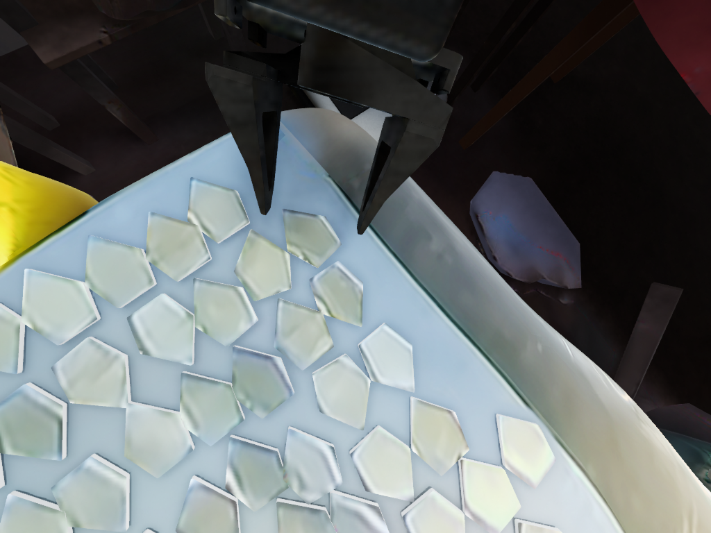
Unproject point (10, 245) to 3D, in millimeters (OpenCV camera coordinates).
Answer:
(-256, -16, 186)

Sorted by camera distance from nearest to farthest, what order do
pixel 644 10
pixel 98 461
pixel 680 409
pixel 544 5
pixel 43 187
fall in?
pixel 98 461 < pixel 43 187 < pixel 644 10 < pixel 544 5 < pixel 680 409

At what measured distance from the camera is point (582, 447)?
0.22 meters

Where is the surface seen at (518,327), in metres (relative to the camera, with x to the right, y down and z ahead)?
(0.153, 0.058, 0.235)

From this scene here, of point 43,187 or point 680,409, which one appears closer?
point 43,187

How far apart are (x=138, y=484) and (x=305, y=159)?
0.28m

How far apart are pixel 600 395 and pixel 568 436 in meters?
0.07

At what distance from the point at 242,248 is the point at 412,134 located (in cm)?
15.5

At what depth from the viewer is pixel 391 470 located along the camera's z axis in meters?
0.19

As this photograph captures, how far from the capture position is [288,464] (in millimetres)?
189

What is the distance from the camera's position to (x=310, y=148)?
231mm

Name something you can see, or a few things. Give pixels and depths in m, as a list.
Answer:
- light blue tiled board [449,353]: 0.218 m

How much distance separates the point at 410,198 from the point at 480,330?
13.9cm

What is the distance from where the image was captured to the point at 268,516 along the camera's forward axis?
191 millimetres

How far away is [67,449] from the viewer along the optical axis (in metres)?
0.18

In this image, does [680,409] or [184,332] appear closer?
[184,332]

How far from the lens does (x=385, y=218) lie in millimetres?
236

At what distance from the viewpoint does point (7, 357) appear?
0.17m
